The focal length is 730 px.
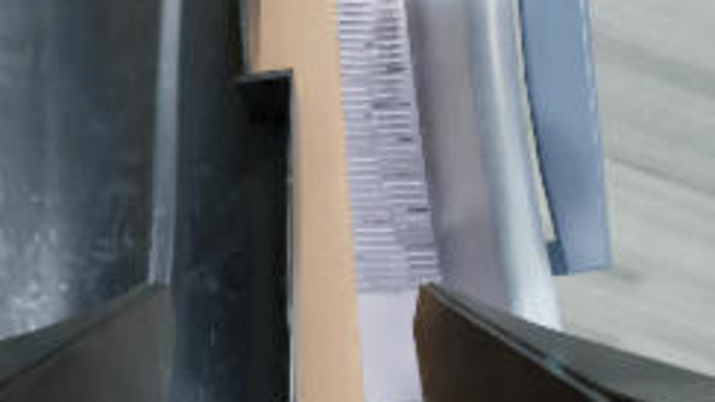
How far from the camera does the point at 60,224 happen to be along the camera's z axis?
21.2 centimetres

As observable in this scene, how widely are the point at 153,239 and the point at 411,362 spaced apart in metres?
0.183

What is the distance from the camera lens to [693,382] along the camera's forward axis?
59 millimetres

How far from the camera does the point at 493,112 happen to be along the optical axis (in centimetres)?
29.9

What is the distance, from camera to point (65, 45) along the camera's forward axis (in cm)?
21.6

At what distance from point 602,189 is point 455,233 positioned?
6.9 centimetres

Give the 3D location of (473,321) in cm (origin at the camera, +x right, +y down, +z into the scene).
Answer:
(1.3, 1.4, 8.7)

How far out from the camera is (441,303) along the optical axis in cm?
10.2

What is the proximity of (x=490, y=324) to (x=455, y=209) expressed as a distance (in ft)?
0.838

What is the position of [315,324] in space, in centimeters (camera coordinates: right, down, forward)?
(-1.4, 3.8, 22.5)

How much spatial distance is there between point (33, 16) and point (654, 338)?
0.790 metres

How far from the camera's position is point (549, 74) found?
30.4 cm

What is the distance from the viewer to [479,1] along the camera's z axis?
30.4 cm

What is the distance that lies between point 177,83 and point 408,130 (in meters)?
0.170

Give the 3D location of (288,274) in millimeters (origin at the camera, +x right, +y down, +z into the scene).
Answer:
(-17, 17, 172)

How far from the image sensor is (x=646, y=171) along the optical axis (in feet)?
2.821

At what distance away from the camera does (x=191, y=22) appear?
0.706ft

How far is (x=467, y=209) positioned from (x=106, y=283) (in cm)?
16.6
